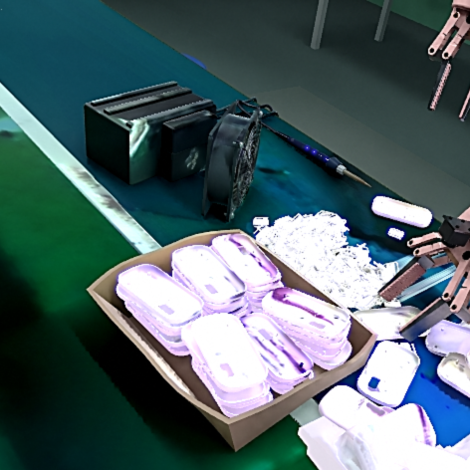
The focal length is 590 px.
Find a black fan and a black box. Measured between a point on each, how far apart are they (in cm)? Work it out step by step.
Black fan: at (225, 169), depth: about 73.9 cm
Black box: at (137, 149), depth: about 79.1 cm
Offset in the image plane: about 12.8 cm
Depth offset = 79.1 - 73.9 = 5.2 cm
Distance = sqrt(offset in the image plane^2 + depth offset^2) = sqrt(12.8^2 + 5.2^2) = 13.8 cm
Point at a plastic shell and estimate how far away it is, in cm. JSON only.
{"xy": [227, 348], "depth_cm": 53.3}
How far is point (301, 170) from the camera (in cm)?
93.2
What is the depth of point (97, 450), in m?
0.487
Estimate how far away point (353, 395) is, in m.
0.565
